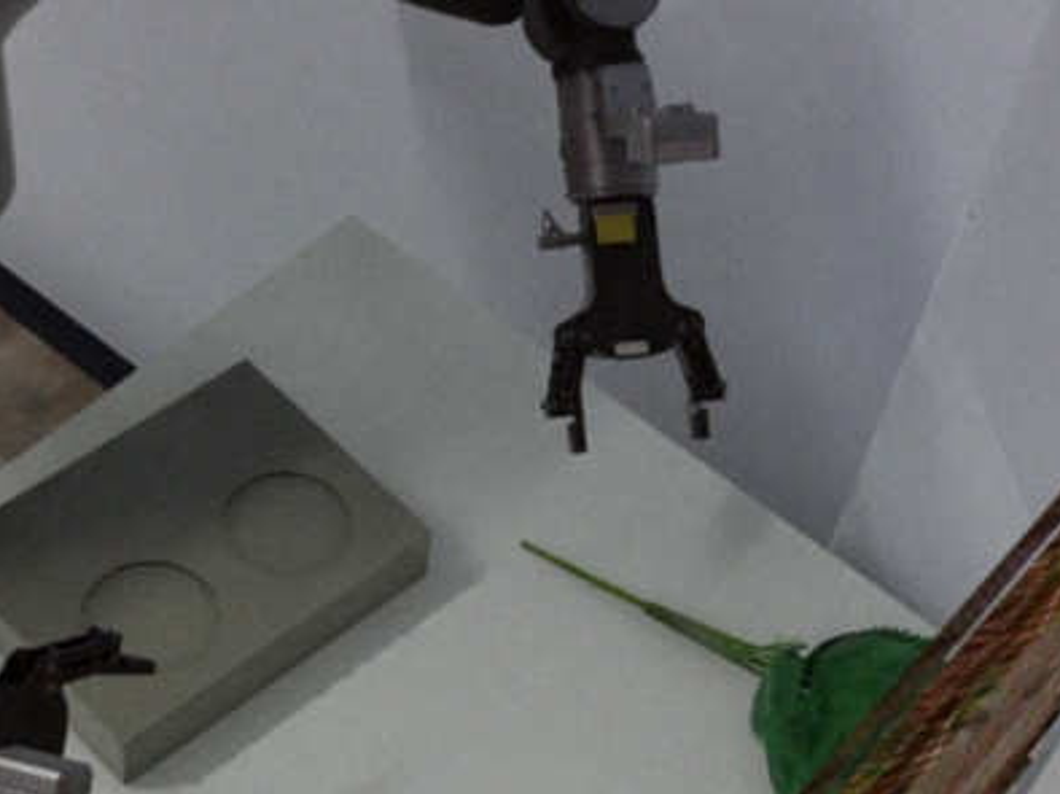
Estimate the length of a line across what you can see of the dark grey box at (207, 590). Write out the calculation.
Actual span ≈ 18.8 cm
Endpoints: (104, 444), (273, 683)
Span in pixels = √((273 − 104)² + (683 − 444)²) = 293 px
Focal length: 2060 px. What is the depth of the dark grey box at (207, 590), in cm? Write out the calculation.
Distance from the camera = focal length × actual span ÷ span in pixels = 2060 × 18.8 ÷ 293 = 132.2 cm
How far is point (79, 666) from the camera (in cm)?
105.0
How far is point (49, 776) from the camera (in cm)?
88.9
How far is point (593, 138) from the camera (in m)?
1.223
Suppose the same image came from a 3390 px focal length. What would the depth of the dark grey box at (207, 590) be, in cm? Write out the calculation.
Distance from the camera = focal length × actual span ÷ span in pixels = 3390 × 18.8 ÷ 293 = 217.5 cm
